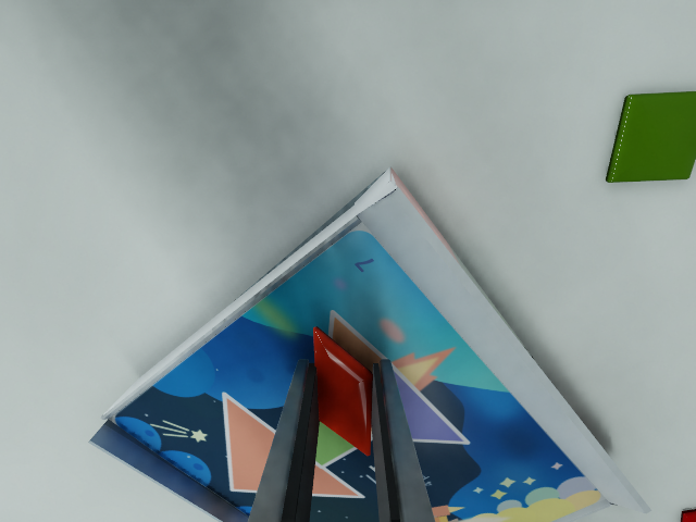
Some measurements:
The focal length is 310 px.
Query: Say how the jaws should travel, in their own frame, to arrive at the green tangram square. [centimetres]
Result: 11.9 cm to the right, then 8.5 cm up, then 2.6 cm forward
